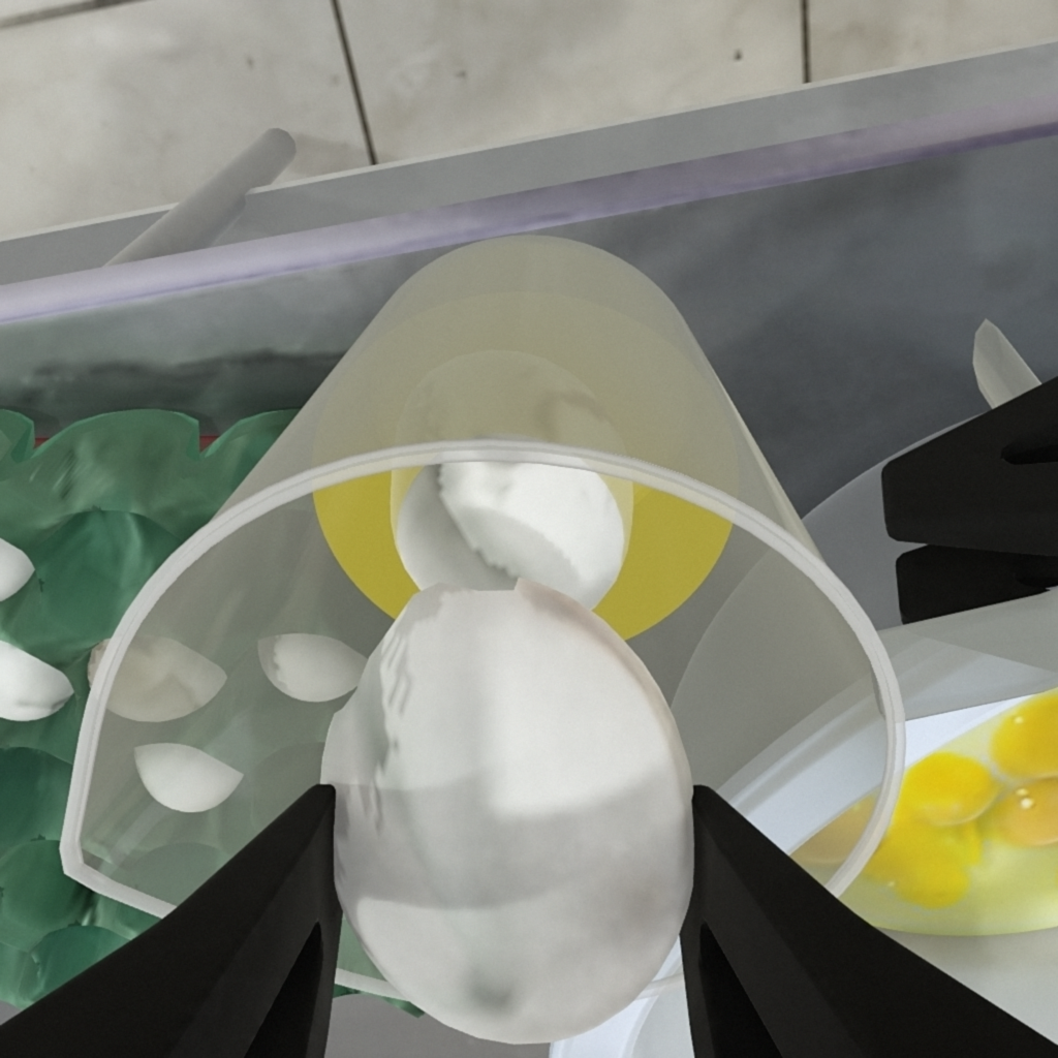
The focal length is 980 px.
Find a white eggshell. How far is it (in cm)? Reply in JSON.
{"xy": [524, 714], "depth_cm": 9.2}
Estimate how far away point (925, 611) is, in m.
0.131
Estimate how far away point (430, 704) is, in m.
0.093
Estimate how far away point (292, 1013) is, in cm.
9.4
